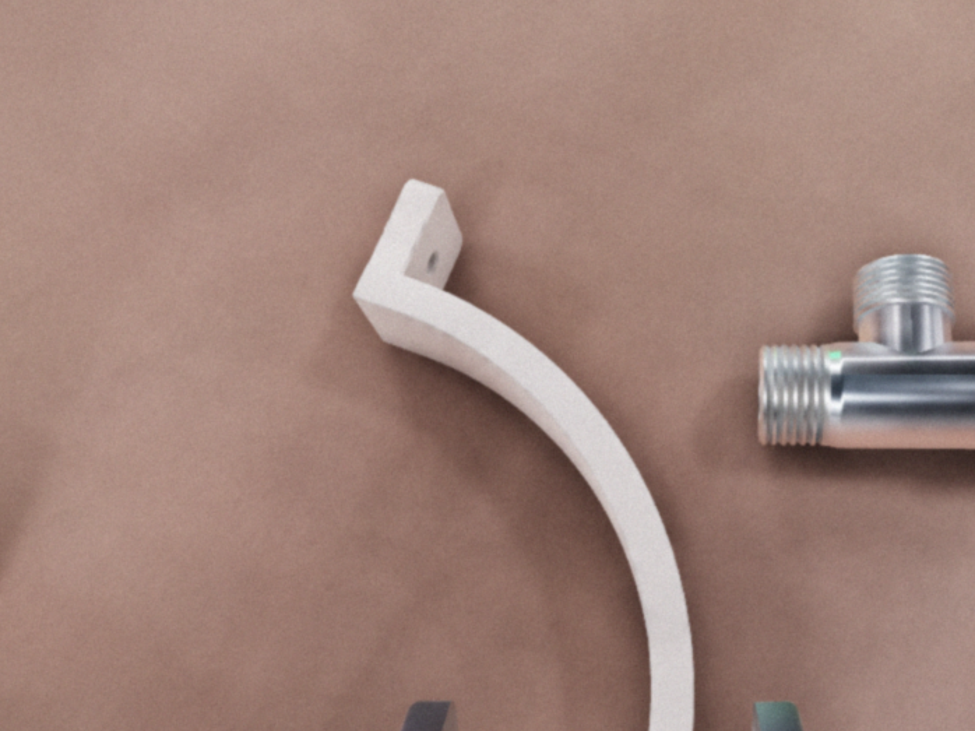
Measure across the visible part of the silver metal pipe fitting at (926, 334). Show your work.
Actual size ≈ 3.7 cm
Endpoints: (918, 448), (933, 257)
Apparent size = √((933 - 918)² + (448 - 257)²) = 192 px
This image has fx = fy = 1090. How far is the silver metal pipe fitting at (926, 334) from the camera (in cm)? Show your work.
Depth = focal length · actual size / apparent size = 1090 · 3.7 / 192 = 21.0 cm
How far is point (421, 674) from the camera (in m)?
0.21
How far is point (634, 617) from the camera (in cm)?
21.1
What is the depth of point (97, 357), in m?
0.23
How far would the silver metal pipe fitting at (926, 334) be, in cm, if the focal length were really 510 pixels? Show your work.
Depth = focal length · actual size / apparent size = 510 · 3.7 / 192 = 9.8 cm
